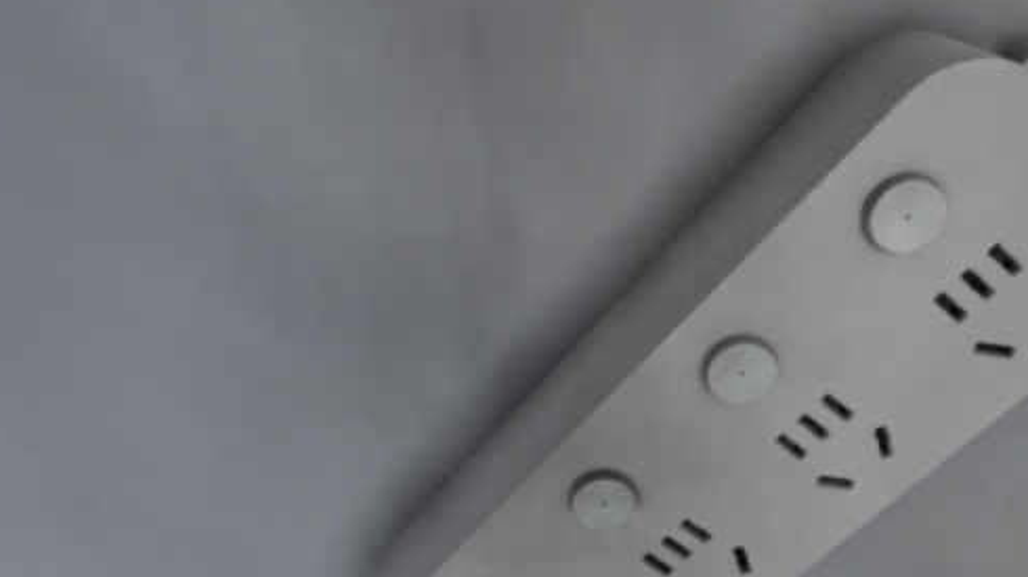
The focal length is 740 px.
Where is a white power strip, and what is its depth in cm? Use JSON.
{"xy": [984, 265], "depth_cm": 14.0}
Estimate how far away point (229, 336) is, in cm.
18.0
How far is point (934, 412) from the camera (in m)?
0.153
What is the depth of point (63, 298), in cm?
17.6
